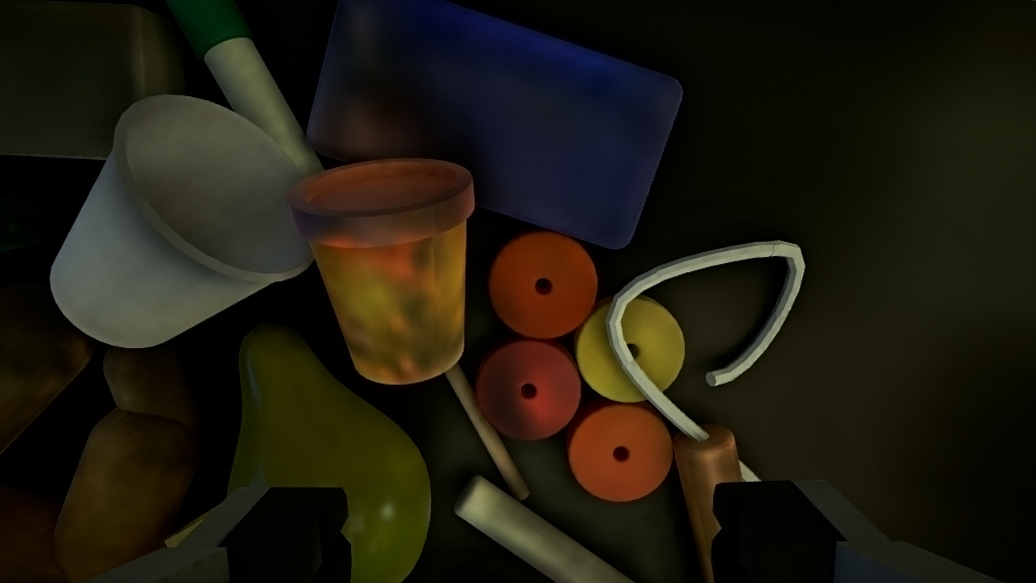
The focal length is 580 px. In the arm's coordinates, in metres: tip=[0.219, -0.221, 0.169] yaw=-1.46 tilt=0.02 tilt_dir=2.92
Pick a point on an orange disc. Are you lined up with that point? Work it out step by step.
Orange disc: pixel (516, 296)
Where the gripper would land: (533, 330)
Gap right in the picture ≈ -0.005 m
Gap up in the picture ≈ 0.015 m
Picture right, in the arm's axes = (cos(yaw), sin(yaw)) = (cos(-1.46), sin(-1.46)) = (0.111, -0.994)
Picture up, in the arm's axes = (-sin(yaw), cos(yaw)) = (0.994, 0.111)
Move = gap right · picture right + gap up · picture up = -0.005 · (0.111, -0.994) + 0.015 · (0.994, 0.111) = (0.014, 0.007) m
Goal = tip + move = (0.219, -0.221) + (0.014, 0.007) = (0.233, -0.214) m
Distance to move = √(0.014² + 0.007²) = 0.016 m
Lined up (within 0.02 m)? 0.016 < 0.02, so yes
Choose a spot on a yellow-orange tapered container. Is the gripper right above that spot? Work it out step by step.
Yellow-orange tapered container: pixel (394, 258)
Where the gripper would land: (533, 330)
Gap right in the picture ≈ -0.034 m
Gap up in the picture ≈ 0.033 m
Picture right, in the arm's axes = (cos(yaw), sin(yaw)) = (cos(-1.46), sin(-1.46)) = (0.111, -0.994)
Picture up, in the arm's axes = (-sin(yaw), cos(yaw)) = (0.994, 0.111)
Move = gap right · picture right + gap up · picture up = -0.034 · (0.111, -0.994) + 0.033 · (0.994, 0.111) = (0.029, 0.037) m
Goal = tip + move = (0.219, -0.221) + (0.029, 0.037) = (0.248, -0.184) m
Distance to move = √(0.029² + 0.037²) = 0.047 m
Lined up (within 0.02 m)? 0.047 ≥ 0.02, so no
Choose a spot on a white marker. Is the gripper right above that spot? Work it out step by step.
White marker: pixel (486, 501)
Where the gripper would land: (533, 330)
Gap right in the picture ≈ -0.017 m
Gap up in the picture ≈ -0.056 m
Picture right, in the arm's axes = (cos(yaw), sin(yaw)) = (cos(-1.46), sin(-1.46)) = (0.111, -0.994)
Picture up, in the arm's axes = (-sin(yaw), cos(yaw)) = (0.994, 0.111)
Move = gap right · picture right + gap up · picture up = -0.017 · (0.111, -0.994) + (-0.056) · (0.994, 0.111) = (-0.058, 0.011) m
Goal = tip + move = (0.219, -0.221) + (-0.058, 0.011) = (0.161, -0.210) m
Distance to move = √((-0.058)² + 0.011²) = 0.059 m
Lined up (within 0.02 m)? 0.059 ≥ 0.02, so no
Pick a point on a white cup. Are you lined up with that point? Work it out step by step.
White cup: pixel (217, 174)
Where the gripper would land: (533, 330)
Gap right in the picture ≈ -0.097 m
Gap up in the picture ≈ 0.056 m
Picture right, in the arm's axes = (cos(yaw), sin(yaw)) = (cos(-1.46), sin(-1.46)) = (0.111, -0.994)
Picture up, in the arm's axes = (-sin(yaw), cos(yaw)) = (0.994, 0.111)
Move = gap right · picture right + gap up · picture up = -0.097 · (0.111, -0.994) + 0.056 · (0.994, 0.111) = (0.045, 0.103) m
Goal = tip + move = (0.219, -0.221) + (0.045, 0.103) = (0.264, -0.118) m
Distance to move = √(0.045² + 0.103²) = 0.112 m
Lined up (within 0.02 m)? 0.112 ≥ 0.02, so no
